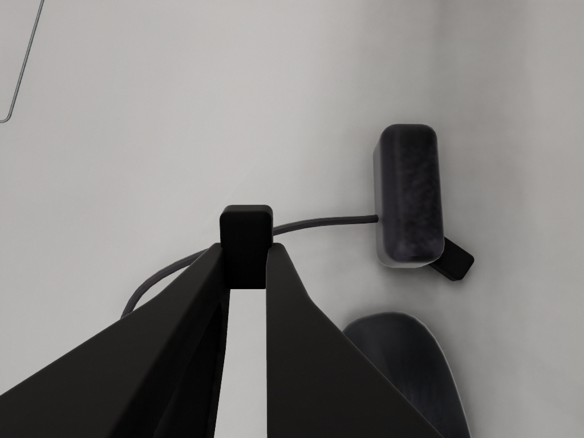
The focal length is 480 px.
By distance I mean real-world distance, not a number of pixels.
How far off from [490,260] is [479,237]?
0.55 inches

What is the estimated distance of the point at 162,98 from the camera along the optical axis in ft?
0.925

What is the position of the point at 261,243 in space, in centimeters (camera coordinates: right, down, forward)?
(-0.7, 0.5, 10.8)

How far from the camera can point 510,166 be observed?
274 millimetres

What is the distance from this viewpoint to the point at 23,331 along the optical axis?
9.98 inches

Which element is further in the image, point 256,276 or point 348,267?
point 348,267

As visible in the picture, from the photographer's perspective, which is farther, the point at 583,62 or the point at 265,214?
the point at 583,62

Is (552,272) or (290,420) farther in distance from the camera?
(552,272)

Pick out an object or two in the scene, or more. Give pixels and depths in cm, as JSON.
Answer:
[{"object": "black power adapter", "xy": [417, 236], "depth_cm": 22.5}, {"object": "small black plug", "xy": [237, 235], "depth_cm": 10.7}]

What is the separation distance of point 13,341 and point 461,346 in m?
0.239

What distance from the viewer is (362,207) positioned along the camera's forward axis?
0.882 ft

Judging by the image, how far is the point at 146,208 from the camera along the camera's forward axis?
26.8 cm

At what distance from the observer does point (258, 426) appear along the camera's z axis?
0.244 metres

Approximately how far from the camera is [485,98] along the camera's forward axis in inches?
11.15

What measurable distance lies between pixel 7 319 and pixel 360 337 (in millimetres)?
188

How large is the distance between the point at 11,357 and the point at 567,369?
29.4cm

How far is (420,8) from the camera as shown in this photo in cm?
29.6

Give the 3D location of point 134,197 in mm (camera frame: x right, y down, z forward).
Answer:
(-89, -12, 269)
